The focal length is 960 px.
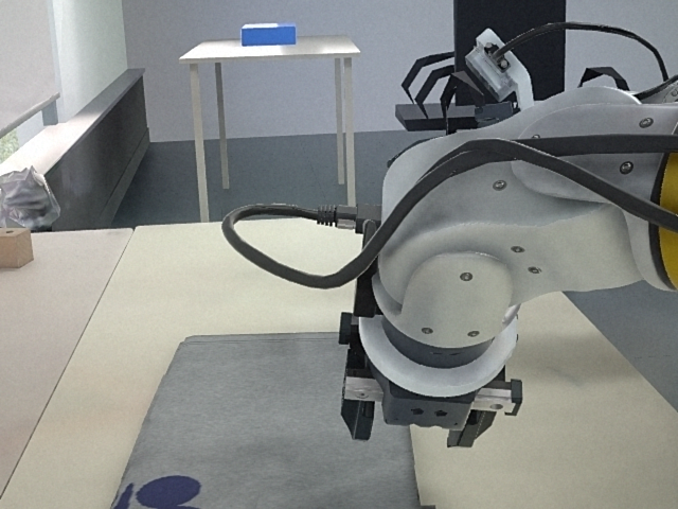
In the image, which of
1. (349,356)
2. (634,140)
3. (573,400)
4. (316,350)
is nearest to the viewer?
(634,140)

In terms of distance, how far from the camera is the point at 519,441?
1.852ft

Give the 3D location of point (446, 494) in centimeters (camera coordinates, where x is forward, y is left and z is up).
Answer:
(51.0, -5.7, -12.7)

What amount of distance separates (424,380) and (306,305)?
42.4 centimetres

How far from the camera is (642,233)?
29.0 cm

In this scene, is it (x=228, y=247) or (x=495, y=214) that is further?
(x=228, y=247)

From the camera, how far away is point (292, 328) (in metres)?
0.759

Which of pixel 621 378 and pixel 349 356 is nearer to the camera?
pixel 349 356

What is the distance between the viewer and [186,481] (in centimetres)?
51.1

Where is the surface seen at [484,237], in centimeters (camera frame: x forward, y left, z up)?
(32.5, -4.9, 0.6)

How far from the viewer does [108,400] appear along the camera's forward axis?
0.639 m

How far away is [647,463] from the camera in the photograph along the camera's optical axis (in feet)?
1.754

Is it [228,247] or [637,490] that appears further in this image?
[228,247]

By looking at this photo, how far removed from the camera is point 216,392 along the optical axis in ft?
2.042

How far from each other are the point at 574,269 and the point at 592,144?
5.3 centimetres

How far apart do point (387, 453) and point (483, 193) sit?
24.9cm

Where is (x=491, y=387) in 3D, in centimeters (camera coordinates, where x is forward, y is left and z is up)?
(42.5, -6.7, -5.9)

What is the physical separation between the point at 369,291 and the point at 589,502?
0.201m

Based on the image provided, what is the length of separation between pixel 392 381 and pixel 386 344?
1.6 cm

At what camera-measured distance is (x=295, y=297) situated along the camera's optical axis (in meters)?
0.832

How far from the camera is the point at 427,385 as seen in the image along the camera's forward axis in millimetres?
390

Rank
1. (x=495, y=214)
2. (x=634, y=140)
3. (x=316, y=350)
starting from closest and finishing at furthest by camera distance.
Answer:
1. (x=634, y=140)
2. (x=495, y=214)
3. (x=316, y=350)

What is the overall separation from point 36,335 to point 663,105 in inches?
22.89
